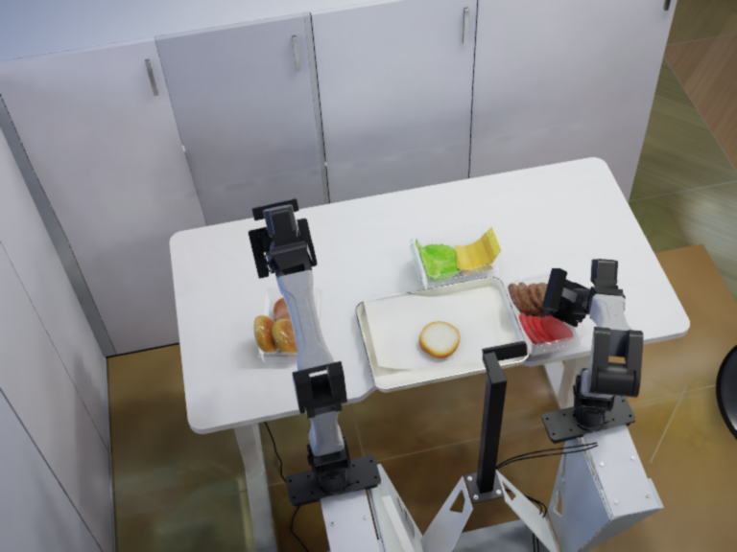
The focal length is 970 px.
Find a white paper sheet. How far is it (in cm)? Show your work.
Location: (405, 321)
Edges: (370, 334), (494, 323)
Span in the image = √((494 - 370)² + (334 - 323)²) = 124 px
True span ≈ 29.7 cm
Distance from the camera = focal length · true span / span in the image = 970 · 29.7 / 124 = 232.3 cm
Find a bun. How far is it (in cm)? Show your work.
Location: (435, 336)
Edges: (422, 330), (456, 348)
Span in the image = √((456 - 422)² + (348 - 330)²) = 38 px
True span ≈ 9.1 cm
Distance from the camera = focal length · true span / span in the image = 970 · 9.1 / 38 = 232.3 cm
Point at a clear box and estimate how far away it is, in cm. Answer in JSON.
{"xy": [468, 237], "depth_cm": 244.7}
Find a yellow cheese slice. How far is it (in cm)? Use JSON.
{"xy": [478, 257], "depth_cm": 239.7}
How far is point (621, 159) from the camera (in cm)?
307.2
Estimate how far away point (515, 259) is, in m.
2.443
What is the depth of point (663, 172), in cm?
375.1
